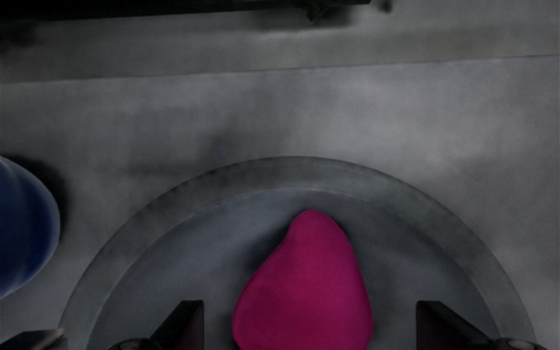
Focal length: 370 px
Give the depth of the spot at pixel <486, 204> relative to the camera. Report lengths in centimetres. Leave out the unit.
12.5
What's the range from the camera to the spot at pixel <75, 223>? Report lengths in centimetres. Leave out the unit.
12.3
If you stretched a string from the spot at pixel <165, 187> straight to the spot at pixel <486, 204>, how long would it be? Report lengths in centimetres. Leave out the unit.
10.7
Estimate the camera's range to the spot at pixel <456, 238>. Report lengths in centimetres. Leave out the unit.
12.3
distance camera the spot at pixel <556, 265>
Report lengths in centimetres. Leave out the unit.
12.6
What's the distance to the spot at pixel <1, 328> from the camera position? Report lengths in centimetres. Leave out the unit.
12.3
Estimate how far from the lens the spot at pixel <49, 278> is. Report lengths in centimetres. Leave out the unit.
12.3
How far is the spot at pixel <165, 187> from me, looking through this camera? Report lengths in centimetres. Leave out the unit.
12.4
